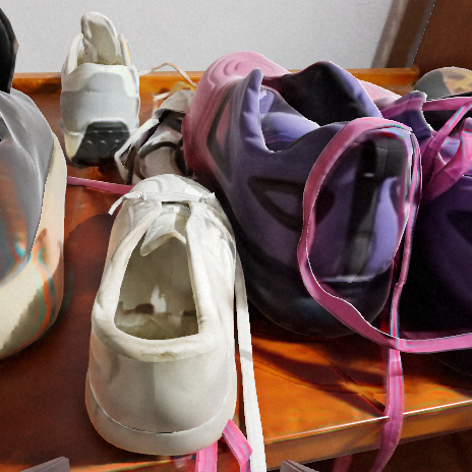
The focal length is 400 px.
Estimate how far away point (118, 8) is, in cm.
55.7
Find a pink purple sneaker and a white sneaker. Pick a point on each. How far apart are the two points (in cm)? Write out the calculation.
Pink purple sneaker: at (289, 189), depth ≈ 20.3 cm
White sneaker: at (156, 311), depth ≈ 20.3 cm
Offset across the image ≈ 9.1 cm
Depth offset = 20.3 - 20.3 = 0.0 cm
Total distance = √(offset across the image² + depth offset²) = √(9.1² + 0.0²) = 9.1 cm
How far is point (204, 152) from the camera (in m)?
0.311
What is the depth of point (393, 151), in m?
0.173
